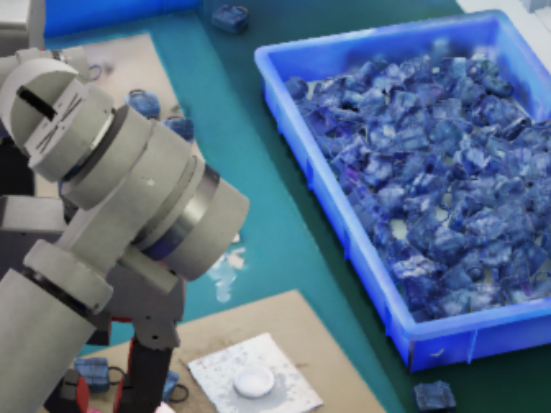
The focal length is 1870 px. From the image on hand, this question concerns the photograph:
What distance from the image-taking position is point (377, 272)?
6.828 ft

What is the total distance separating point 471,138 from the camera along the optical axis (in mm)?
2281

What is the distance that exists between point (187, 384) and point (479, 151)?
489 millimetres

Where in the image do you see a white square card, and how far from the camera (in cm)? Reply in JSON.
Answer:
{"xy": [230, 405], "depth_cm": 198.0}

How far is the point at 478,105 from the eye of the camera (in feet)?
7.793

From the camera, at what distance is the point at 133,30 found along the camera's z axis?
2.504 metres

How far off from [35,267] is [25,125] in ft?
0.448

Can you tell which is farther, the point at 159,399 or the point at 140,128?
the point at 159,399

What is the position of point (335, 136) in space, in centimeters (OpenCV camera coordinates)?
(7.5, -8.7, 234.6)

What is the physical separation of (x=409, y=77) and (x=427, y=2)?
0.803 ft

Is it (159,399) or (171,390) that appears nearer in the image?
(159,399)

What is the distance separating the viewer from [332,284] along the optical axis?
2140 mm

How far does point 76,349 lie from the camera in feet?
4.203

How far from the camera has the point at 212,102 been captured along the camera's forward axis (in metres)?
2.390

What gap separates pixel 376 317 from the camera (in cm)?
213.7

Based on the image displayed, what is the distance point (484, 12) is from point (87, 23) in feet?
1.730

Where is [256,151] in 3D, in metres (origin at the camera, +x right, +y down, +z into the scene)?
(-0.023, -0.068, 2.318)
